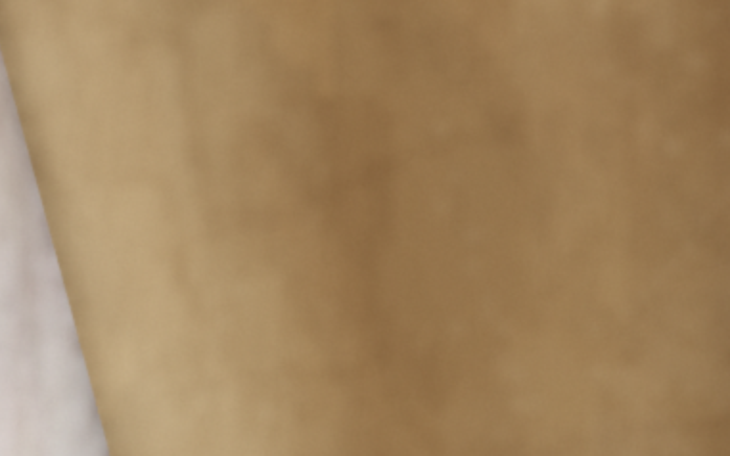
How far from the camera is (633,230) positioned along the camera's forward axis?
14.62 inches

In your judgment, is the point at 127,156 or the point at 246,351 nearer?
the point at 127,156

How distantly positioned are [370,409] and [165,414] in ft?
0.193

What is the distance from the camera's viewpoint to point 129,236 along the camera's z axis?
37.5 cm

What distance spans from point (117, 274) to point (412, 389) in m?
0.088

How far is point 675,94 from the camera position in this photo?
13.87 inches

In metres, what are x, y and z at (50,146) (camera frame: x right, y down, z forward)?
(-0.081, -0.021, 0.363)

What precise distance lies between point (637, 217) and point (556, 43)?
0.178 ft

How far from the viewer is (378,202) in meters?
0.369

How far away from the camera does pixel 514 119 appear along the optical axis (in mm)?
357

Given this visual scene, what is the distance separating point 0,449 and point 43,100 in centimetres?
9.0

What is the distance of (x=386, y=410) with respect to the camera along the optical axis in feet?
1.317

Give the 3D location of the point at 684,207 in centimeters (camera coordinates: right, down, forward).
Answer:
(8.4, -0.5, 36.8)

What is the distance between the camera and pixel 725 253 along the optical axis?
1.228 ft

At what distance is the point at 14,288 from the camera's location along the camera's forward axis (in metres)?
0.341

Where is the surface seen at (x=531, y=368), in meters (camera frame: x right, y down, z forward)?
(0.047, 0.039, 0.393)

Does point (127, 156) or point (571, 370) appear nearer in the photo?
point (127, 156)

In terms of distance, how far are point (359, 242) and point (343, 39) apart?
58 millimetres

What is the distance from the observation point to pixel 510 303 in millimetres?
383

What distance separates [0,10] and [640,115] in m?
0.161
